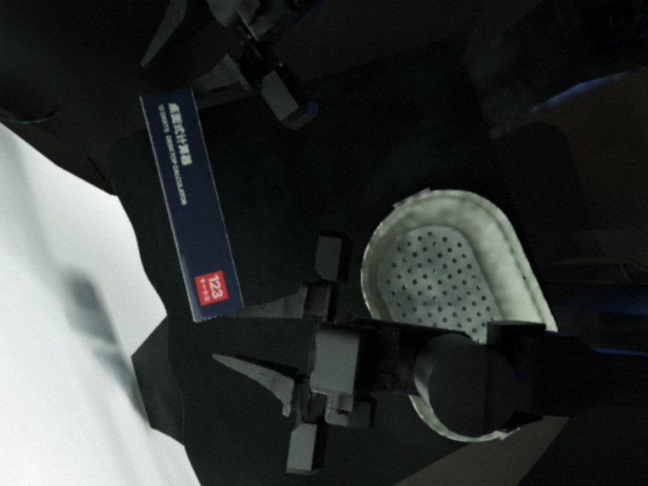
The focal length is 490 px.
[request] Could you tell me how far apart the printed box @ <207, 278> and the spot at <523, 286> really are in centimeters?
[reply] 42.8cm
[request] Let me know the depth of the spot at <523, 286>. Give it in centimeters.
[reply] 63.1cm
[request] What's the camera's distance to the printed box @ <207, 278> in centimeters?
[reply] 38.0cm
